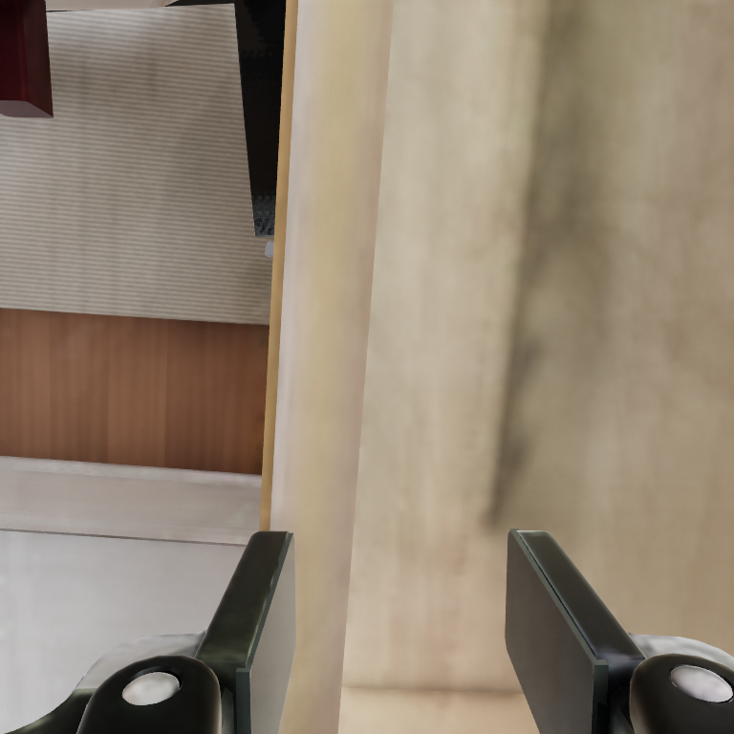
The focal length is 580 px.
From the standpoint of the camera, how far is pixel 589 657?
0.062m

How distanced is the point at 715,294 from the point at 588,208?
0.257ft

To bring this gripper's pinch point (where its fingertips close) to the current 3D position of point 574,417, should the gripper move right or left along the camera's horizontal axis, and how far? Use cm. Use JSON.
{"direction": "right", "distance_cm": 10.0}

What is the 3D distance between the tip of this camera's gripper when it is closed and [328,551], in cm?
2.5

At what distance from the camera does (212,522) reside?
2.320 ft

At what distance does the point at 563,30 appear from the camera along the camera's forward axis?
266mm

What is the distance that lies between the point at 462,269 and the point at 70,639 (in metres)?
0.438

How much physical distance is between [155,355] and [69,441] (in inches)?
7.06

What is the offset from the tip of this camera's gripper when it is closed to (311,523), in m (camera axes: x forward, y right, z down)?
(0.016, -0.017, -0.006)

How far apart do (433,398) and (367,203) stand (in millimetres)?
185

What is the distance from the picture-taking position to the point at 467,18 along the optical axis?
0.865ft

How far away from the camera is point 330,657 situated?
0.416ft

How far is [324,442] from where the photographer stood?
0.115 m

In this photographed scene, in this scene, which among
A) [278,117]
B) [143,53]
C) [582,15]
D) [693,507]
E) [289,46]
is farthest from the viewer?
[143,53]

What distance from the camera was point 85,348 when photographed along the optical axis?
82.2cm

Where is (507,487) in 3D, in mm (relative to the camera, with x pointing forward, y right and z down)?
(298, 72, 62)

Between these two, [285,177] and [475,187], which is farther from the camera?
[475,187]

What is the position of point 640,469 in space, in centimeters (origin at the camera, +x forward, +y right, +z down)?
(30.0, 14.2, 5.3)

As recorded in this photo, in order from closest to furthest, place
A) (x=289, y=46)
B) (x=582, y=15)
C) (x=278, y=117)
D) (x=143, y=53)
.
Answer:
1. (x=289, y=46)
2. (x=582, y=15)
3. (x=278, y=117)
4. (x=143, y=53)

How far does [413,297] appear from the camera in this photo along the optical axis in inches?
11.09

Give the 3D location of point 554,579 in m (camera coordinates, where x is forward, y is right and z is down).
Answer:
(0.079, 0.025, 0.029)

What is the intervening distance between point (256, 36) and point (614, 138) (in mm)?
496

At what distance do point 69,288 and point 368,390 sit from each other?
0.673m

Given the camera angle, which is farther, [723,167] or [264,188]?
[264,188]

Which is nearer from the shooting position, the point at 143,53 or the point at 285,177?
the point at 285,177

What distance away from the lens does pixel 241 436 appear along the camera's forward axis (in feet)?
2.792

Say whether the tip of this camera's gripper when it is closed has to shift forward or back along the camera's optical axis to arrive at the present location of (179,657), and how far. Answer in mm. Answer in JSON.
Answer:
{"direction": "back", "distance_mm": 43}
